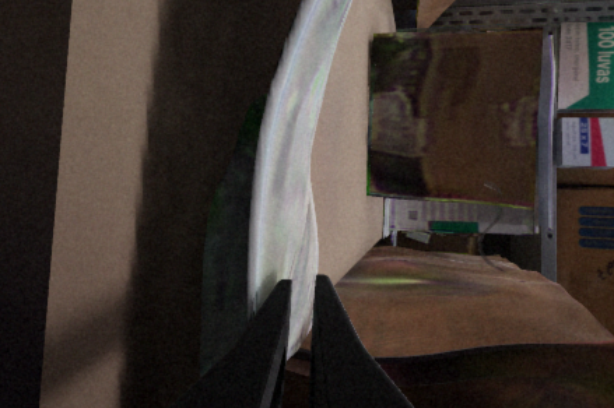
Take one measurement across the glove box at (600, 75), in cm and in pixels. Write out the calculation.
Physical size: about 17.8 cm
Edge pixels: (600, 22), (600, 113)
Size in the image = 113 - 22 = 91 px
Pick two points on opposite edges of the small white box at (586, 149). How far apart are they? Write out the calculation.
Physical size: about 9.9 cm
Edge pixels: (586, 117), (586, 169)
Size in the image = 169 - 117 = 52 px
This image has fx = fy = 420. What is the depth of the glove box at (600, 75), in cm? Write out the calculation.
Distance from the camera = focal length * physical size / size in the image = 420 * 17.8 / 91 = 82.2 cm
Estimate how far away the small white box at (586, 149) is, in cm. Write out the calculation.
Distance from the camera = focal length * physical size / size in the image = 420 * 9.9 / 52 = 80.0 cm
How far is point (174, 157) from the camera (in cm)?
10.8
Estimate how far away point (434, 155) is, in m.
0.450
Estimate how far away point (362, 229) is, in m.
0.445
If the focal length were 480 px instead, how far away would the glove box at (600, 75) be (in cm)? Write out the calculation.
Distance from the camera = focal length * physical size / size in the image = 480 * 17.8 / 91 = 93.9 cm
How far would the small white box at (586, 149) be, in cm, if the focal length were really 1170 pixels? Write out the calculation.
Distance from the camera = focal length * physical size / size in the image = 1170 * 9.9 / 52 = 222.8 cm
